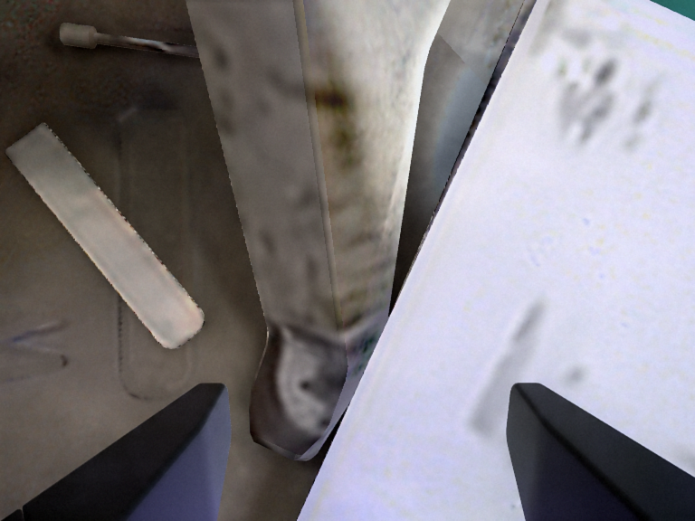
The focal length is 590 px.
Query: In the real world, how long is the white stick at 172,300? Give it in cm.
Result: 9.6 centimeters.
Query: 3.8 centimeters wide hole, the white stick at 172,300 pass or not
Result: Yes.
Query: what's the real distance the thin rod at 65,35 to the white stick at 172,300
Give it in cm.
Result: 10.5 centimeters.
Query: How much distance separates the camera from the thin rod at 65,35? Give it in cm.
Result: 21.3 centimeters.
